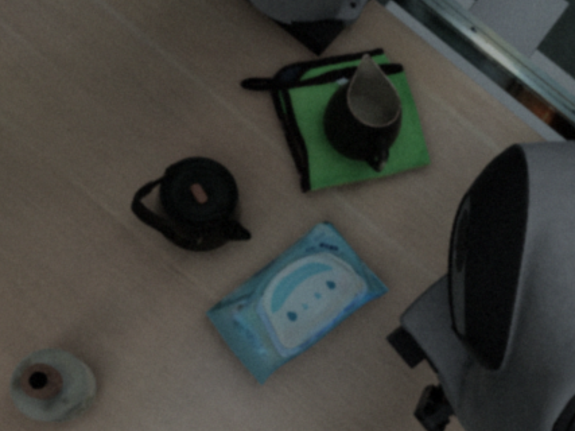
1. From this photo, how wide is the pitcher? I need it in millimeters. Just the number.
83
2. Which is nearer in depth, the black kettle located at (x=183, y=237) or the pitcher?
black kettle
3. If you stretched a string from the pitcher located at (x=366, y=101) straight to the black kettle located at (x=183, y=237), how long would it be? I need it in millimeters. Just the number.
304
